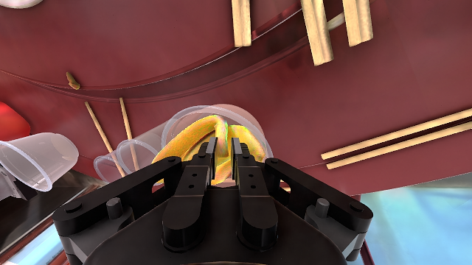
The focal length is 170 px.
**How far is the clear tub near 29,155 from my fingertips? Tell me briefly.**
37.6 cm.

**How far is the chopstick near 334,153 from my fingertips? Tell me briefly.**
15.0 cm.

